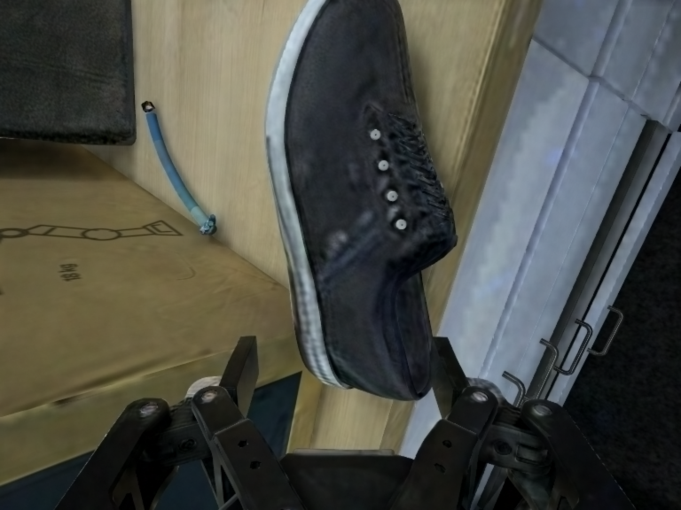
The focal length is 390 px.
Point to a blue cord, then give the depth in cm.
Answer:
[155, 132], 48.1 cm

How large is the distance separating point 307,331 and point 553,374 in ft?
2.33

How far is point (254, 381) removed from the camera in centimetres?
17.3

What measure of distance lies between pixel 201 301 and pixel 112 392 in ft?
0.34

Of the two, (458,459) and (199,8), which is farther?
(199,8)

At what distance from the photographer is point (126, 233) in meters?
0.39

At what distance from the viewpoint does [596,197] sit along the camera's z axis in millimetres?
489

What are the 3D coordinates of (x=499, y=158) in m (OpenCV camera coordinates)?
(0.107, -0.065, 0.262)

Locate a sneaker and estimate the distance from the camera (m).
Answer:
(342,225), 0.200 m

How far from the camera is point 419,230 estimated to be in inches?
7.79

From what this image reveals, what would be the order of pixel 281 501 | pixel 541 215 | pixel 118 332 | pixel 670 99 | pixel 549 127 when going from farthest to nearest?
pixel 670 99 → pixel 541 215 → pixel 549 127 → pixel 118 332 → pixel 281 501

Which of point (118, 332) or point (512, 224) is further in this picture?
point (512, 224)

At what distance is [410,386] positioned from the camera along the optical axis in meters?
0.21

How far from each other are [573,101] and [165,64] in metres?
0.43

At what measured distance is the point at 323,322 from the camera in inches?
8.94

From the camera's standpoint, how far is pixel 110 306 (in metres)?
0.27

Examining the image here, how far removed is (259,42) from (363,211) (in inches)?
8.78

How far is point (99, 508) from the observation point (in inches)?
3.71

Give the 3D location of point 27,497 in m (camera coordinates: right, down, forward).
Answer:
(-0.153, 0.119, 0.191)
